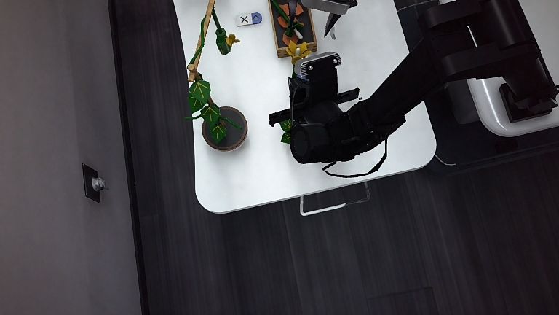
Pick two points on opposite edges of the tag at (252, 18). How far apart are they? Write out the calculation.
Physical size: about 5.3 cm
Edge pixels: (236, 21), (262, 17)
Apparent size = sqrt((262 - 236)^2 + (21 - 17)^2) = 26 px
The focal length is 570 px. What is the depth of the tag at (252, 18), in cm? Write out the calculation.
Distance = focal length * physical size / apparent size = 570 * 5.3 / 26 = 116.2 cm
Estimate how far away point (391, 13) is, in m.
1.160
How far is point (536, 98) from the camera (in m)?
0.875
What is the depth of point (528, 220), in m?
1.677
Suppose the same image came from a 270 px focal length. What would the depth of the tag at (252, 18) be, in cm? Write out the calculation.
Distance = focal length * physical size / apparent size = 270 * 5.3 / 26 = 55.0 cm
